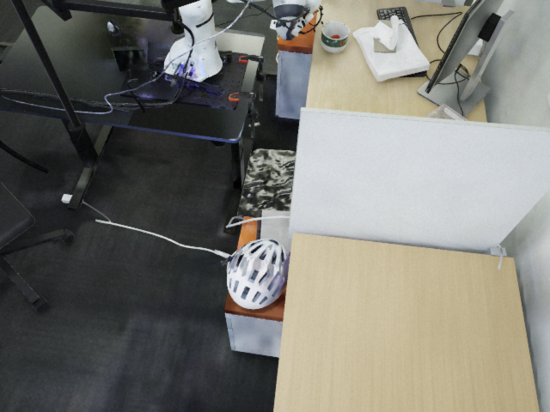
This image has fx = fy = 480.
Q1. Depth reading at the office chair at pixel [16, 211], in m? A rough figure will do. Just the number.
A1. 1.9

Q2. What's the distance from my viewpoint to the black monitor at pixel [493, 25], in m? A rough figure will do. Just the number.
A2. 1.7

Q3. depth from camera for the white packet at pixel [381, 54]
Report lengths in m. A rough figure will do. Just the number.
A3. 2.1

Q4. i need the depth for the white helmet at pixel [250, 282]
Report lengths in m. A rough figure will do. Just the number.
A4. 1.6

